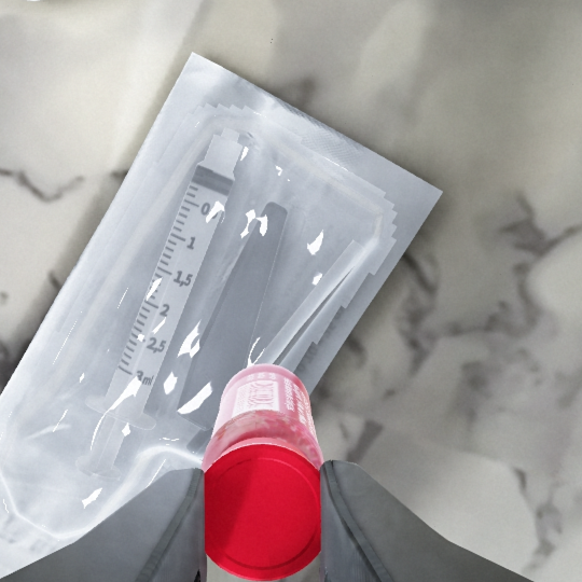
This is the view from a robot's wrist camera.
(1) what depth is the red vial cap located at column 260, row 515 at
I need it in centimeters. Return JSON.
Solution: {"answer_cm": 10.9}
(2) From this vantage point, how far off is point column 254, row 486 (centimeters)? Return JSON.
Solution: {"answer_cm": 10.8}
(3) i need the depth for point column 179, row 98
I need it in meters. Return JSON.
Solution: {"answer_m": 0.202}
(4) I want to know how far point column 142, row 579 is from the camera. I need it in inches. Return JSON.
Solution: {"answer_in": 2.5}
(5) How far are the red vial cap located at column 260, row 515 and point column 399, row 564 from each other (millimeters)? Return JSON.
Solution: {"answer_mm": 42}
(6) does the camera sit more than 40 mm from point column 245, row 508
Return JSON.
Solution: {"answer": true}
